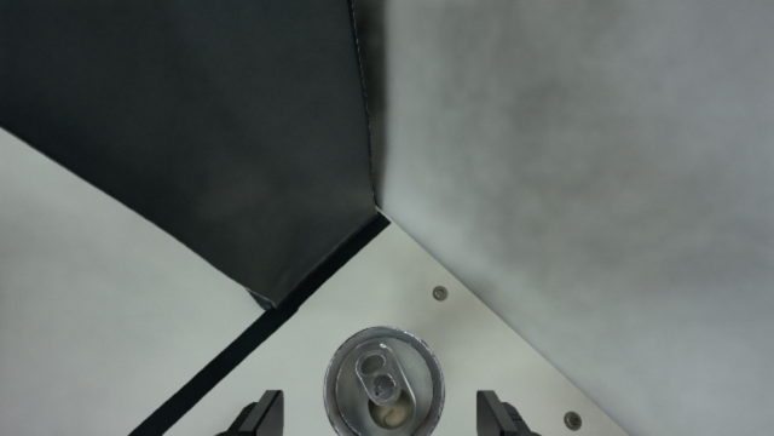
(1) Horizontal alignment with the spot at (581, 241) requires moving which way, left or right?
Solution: Right
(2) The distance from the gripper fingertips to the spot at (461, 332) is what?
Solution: 6.7 inches
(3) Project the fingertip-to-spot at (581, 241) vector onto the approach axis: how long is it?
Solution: 0.3 inches
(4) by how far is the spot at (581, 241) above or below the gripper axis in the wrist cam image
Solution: 2.9 inches up
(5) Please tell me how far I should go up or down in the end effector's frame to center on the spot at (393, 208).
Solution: 3.7 inches up
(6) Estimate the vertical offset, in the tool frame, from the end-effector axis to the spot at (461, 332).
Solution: 0.4 inches down
